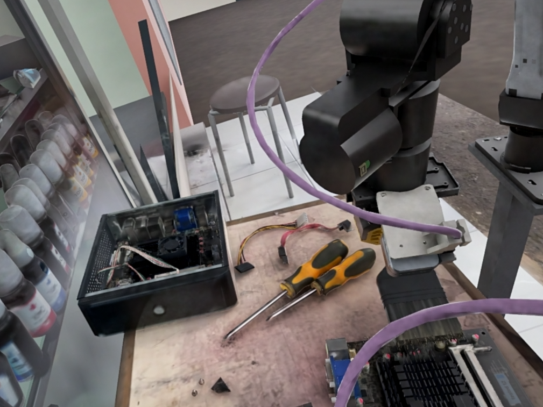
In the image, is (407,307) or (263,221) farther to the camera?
(263,221)

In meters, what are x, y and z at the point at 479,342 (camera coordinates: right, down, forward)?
(0.215, 0.144, 0.424)

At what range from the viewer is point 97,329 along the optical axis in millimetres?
482

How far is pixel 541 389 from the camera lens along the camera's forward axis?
38.1cm

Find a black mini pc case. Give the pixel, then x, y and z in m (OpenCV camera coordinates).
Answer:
(158,245), at (-0.166, 0.061, 0.569)

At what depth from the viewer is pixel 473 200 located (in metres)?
1.68

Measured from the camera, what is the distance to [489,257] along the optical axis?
2.492 ft

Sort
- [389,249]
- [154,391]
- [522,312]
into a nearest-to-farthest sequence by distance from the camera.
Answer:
[522,312] → [389,249] → [154,391]

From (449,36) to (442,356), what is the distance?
0.30 m

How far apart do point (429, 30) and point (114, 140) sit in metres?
0.85

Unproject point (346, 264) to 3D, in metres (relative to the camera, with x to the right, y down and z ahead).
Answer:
(0.095, 0.079, 0.512)

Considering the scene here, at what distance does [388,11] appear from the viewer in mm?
279

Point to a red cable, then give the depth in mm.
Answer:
(343, 224), 587 mm

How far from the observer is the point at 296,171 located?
199.0cm

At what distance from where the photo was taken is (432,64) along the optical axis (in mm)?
287

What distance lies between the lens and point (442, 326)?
0.39m

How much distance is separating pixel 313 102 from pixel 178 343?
33.2 cm

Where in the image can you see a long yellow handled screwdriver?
[333,250]

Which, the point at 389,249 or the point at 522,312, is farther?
the point at 389,249

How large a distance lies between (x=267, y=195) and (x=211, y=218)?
4.012 ft
